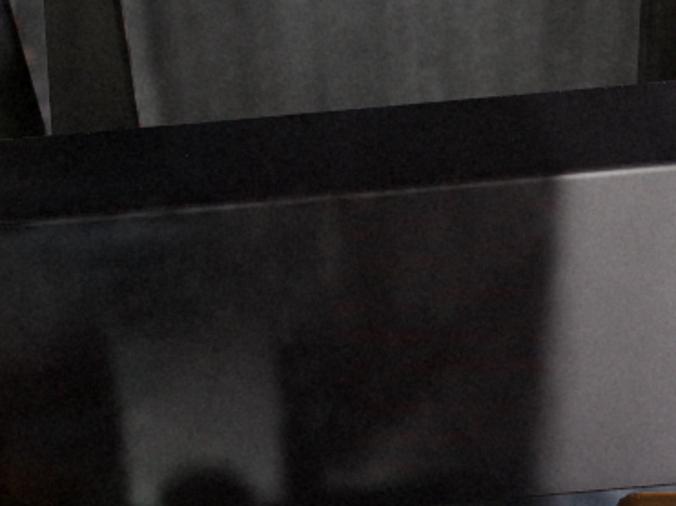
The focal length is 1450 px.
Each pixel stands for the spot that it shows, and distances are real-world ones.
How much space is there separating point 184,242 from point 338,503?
41 mm

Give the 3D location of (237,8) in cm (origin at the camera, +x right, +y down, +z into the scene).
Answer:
(-7.3, -17.9, 105.0)

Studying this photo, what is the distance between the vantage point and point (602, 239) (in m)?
0.157

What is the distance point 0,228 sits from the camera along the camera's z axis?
0.149 m

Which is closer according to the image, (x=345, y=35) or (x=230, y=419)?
(x=230, y=419)

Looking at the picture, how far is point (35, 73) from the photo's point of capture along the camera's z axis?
0.603ft

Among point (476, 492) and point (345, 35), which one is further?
point (345, 35)

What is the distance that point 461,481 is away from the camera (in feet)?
0.572

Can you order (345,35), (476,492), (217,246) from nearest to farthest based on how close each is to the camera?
1. (217,246)
2. (476,492)
3. (345,35)

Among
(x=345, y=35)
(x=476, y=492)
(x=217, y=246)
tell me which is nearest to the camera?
(x=217, y=246)

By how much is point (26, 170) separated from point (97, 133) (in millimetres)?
10

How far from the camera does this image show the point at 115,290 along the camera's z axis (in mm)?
154

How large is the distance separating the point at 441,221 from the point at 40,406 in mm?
50

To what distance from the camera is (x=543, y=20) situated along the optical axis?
1.081 m

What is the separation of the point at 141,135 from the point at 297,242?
24 millimetres

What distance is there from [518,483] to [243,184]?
52mm

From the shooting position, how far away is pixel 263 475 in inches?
6.73

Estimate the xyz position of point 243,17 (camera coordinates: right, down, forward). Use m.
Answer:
(-0.069, -0.173, 1.054)

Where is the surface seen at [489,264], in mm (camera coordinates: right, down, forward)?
(16, 1, 157)

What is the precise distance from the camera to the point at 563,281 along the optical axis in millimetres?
159

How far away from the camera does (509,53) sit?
1.094m
